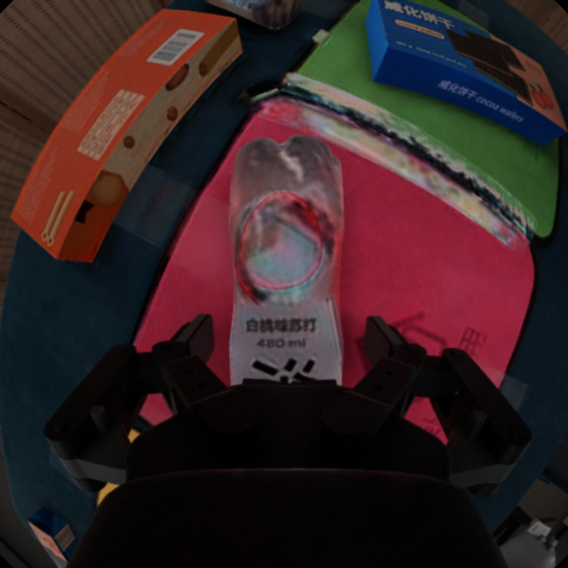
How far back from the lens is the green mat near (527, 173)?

17 centimeters.

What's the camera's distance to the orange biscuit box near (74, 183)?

14 centimeters.

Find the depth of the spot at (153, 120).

16 centimeters.

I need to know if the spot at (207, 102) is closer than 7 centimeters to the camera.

Nope.

